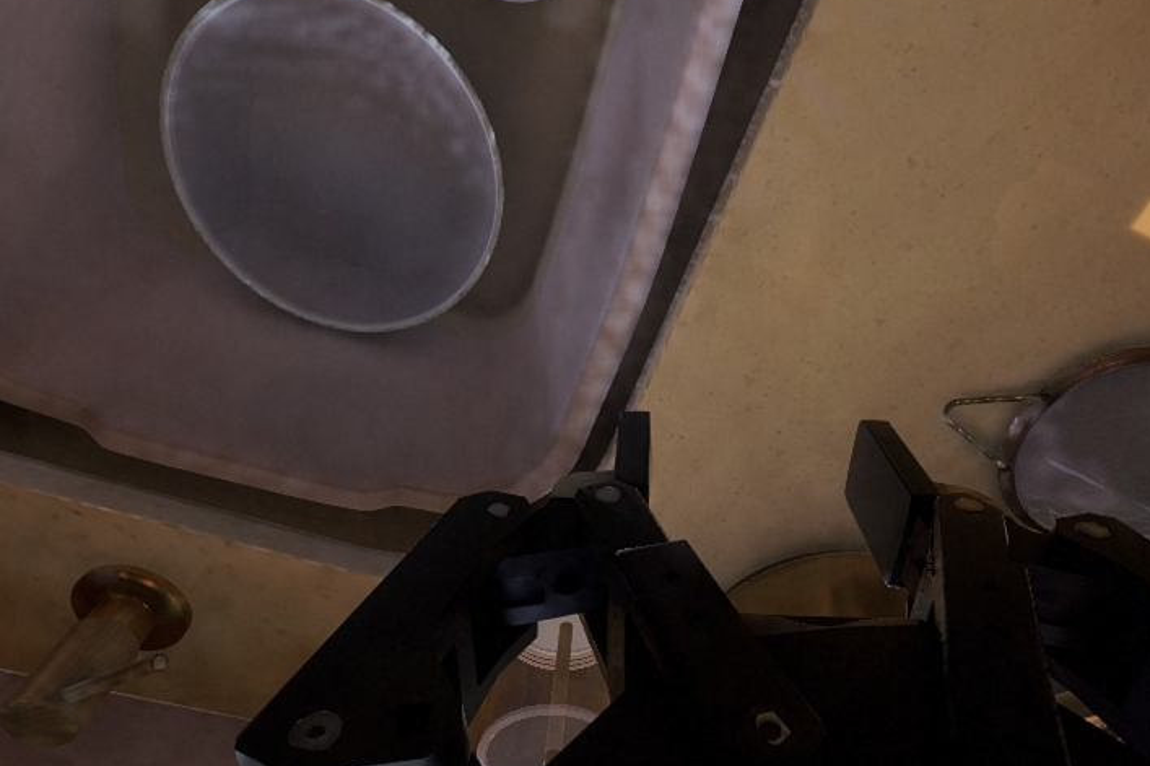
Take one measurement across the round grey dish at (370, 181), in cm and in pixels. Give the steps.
Actual size ≈ 17.6 cm
Edge pixels: (222, 262), (440, 44)
Apparent size = √((440 - 222)² + (262 - 44)²) = 308 px
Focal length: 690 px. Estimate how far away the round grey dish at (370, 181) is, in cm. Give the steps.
Distance = focal length · actual size / apparent size = 690 · 17.6 / 308 = 39.4 cm
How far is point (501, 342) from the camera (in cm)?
45.5
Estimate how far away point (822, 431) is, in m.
0.307
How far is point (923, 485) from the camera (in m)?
0.133
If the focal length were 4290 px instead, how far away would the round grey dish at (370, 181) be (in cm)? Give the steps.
Distance = focal length · actual size / apparent size = 4290 · 17.6 / 308 = 245.1 cm
